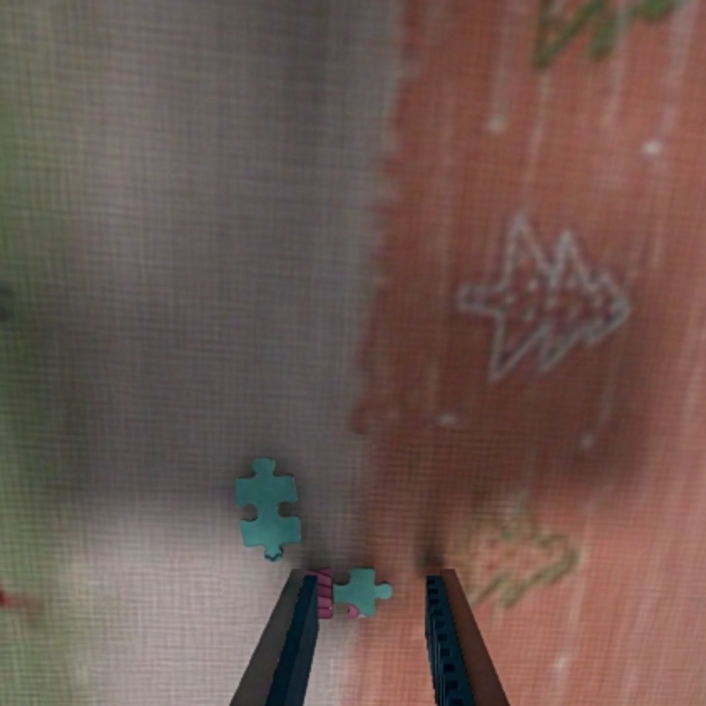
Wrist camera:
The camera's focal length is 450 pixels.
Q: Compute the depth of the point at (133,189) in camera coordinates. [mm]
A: 112 mm
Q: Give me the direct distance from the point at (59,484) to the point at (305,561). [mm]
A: 67 mm
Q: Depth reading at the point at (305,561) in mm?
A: 119 mm
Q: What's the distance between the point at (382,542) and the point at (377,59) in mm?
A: 117 mm
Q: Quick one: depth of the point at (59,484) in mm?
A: 118 mm
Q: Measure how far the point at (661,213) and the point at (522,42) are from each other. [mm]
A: 51 mm
